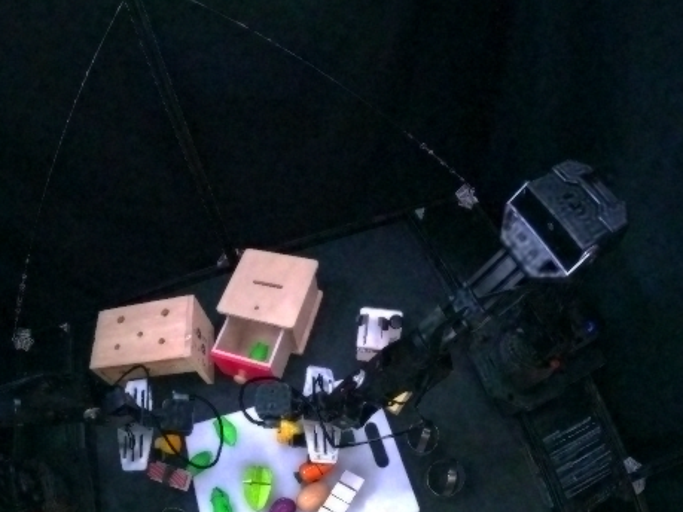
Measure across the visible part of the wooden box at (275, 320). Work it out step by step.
Physical span: about 18.8 cm
Edge pixels: (218, 302), (309, 332)
Apparent span = sqrt((309 - 218)^2 + (332 - 302)^2) = 96 px
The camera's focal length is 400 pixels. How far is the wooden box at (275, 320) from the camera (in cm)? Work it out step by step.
Depth = focal length * physical span / apparent span = 400 * 18.8 / 96 = 78.3 cm
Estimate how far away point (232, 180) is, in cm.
72.9
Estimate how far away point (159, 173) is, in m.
0.667
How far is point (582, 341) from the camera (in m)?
0.596
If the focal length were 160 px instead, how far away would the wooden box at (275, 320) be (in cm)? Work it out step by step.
Depth = focal length * physical span / apparent span = 160 * 18.8 / 96 = 31.3 cm
